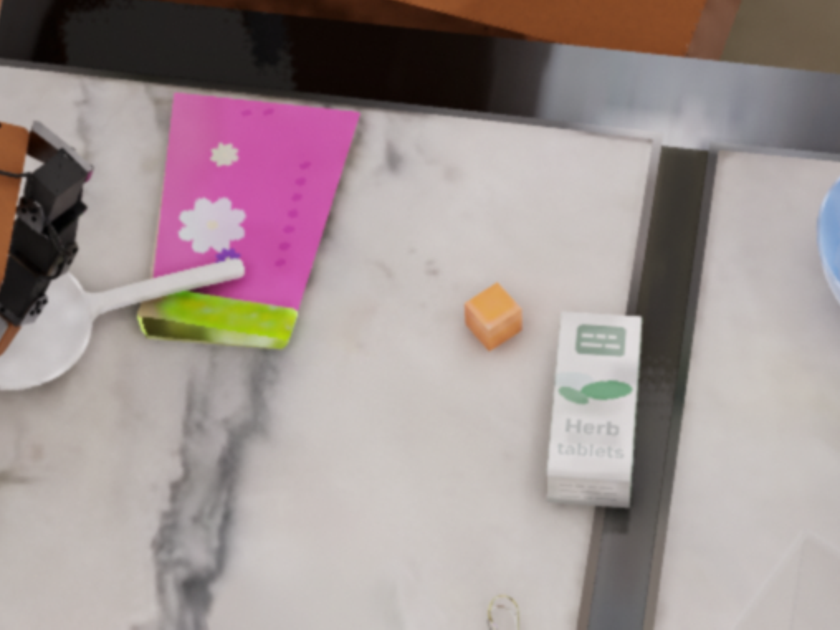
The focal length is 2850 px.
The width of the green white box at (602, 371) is 0.06 meters.
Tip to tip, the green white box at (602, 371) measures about 0.13 meters.
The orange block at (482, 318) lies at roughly 1.98 meters from the camera.
